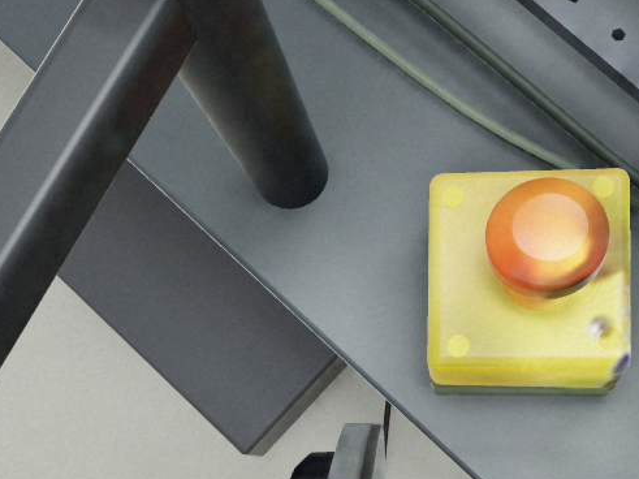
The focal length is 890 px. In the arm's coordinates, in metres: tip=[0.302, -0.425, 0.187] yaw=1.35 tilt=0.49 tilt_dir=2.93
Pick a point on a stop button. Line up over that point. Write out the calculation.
Stop button: pixel (535, 296)
Where the gripper would land: (532, 464)
Offset right in the picture ~ -0.005 m
Offset up in the picture ~ 0.051 m
Picture right, in the arm's axes = (cos(yaw), sin(yaw)) = (cos(1.35), sin(1.35)) = (0.219, 0.976)
Picture up, in the arm's axes = (-sin(yaw), cos(yaw)) = (-0.976, 0.219)
Move = offset right * picture right + offset up * picture up = -0.005 * (0.219, 0.976) + 0.051 * (-0.976, 0.219) = (-0.051, 0.006) m
Target = tip + move = (0.302, -0.425) + (-0.051, 0.006) = (0.251, -0.419) m
Length of the move = sqrt((-0.051)**2 + 0.006**2) = 0.051 m
Already lined up (within 0.02 m)? 0.051 >= 0.02, so no
